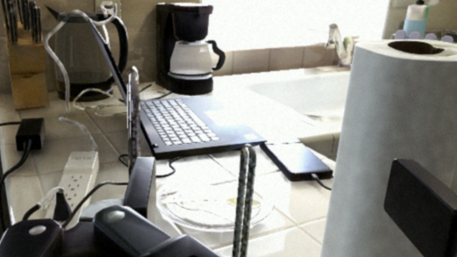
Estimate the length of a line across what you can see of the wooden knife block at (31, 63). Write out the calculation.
Real span: about 8.2 cm
Endpoints: (9, 67), (44, 62)
Span in the image = sqrt((44 - 9)^2 + (67 - 62)^2) = 35 px
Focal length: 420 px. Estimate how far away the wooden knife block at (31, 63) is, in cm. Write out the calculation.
Depth = focal length * real span / span in the image = 420 * 8.2 / 35 = 98.4 cm
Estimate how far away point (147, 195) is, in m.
0.124
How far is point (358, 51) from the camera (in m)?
0.310
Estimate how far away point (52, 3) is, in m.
1.176
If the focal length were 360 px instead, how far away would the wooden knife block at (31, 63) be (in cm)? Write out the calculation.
Depth = focal length * real span / span in the image = 360 * 8.2 / 35 = 84.3 cm
